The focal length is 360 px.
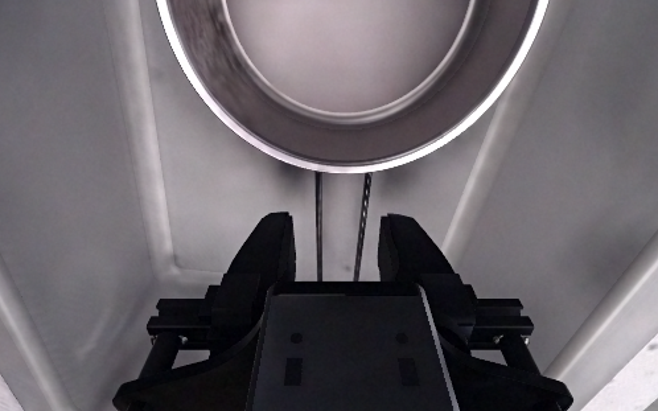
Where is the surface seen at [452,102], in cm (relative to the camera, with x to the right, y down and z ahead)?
(3.9, -3.3, 11.5)

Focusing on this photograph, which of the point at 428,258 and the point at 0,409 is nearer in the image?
the point at 428,258

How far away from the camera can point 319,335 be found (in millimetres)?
55

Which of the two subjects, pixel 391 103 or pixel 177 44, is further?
pixel 391 103

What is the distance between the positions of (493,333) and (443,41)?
0.302ft

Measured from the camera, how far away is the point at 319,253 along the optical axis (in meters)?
0.144

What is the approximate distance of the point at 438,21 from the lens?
0.118 metres

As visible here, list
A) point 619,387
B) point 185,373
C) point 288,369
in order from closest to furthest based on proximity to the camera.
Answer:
point 288,369 → point 185,373 → point 619,387

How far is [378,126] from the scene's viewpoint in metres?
0.132

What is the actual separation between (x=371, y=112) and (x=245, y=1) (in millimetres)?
56

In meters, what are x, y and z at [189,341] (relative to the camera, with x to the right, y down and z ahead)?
(-0.037, 0.037, 0.097)

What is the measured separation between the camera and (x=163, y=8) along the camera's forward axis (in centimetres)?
9.1

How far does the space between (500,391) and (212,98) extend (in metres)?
0.103

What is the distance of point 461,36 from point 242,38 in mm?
73

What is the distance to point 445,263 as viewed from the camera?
105mm

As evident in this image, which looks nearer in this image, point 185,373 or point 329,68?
point 185,373

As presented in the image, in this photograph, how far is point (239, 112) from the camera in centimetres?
11.1

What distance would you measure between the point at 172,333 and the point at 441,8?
0.409ft

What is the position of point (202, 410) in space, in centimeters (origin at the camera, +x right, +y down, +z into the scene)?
(-2.9, 4.7, 8.2)

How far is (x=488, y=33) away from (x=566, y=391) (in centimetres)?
9.8

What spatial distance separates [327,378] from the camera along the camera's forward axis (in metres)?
0.049

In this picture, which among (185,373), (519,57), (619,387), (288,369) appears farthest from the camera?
(619,387)

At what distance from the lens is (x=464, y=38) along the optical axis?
0.120 meters
